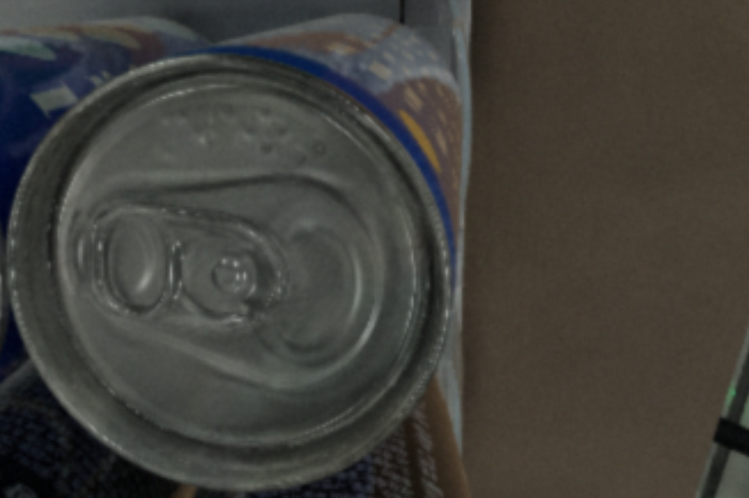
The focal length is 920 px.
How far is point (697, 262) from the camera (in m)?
0.236
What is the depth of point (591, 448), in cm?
25.4
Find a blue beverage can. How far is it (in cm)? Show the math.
Pixel: (235, 331)
Endpoints: (234, 39), (234, 490)
Size in the image = 490 - 39 = 451 px
True size: about 5.4 cm
Distance from the camera = focal length * true size / size in the image = 920 * 5.4 / 451 = 11.0 cm
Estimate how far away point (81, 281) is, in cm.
11.3
